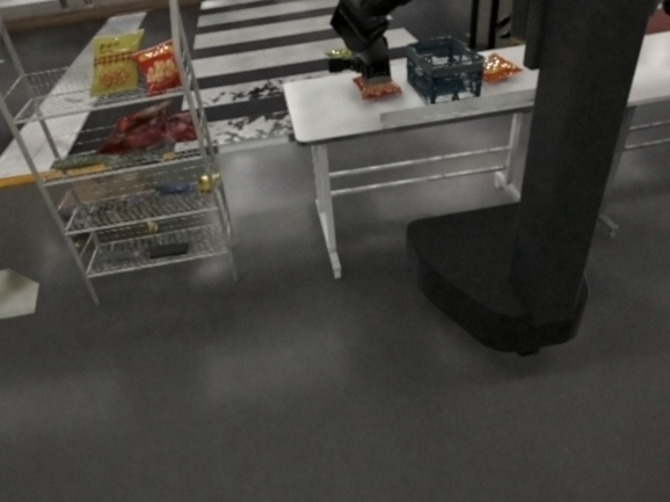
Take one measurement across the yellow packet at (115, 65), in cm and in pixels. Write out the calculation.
Actual size ≈ 22.4 cm
Edge pixels: (114, 92), (118, 34)
Size in pixels = √((118 - 114)² + (92 - 34)²) = 58 px
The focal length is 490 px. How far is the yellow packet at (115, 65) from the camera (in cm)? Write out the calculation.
Depth = focal length · actual size / size in pixels = 490 · 22.4 / 58 = 189.2 cm
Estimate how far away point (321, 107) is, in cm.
201.5
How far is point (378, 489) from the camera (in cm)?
149.6
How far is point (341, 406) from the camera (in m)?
1.736
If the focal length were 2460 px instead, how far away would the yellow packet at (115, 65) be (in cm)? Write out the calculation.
Depth = focal length · actual size / size in pixels = 2460 · 22.4 / 58 = 950.1 cm
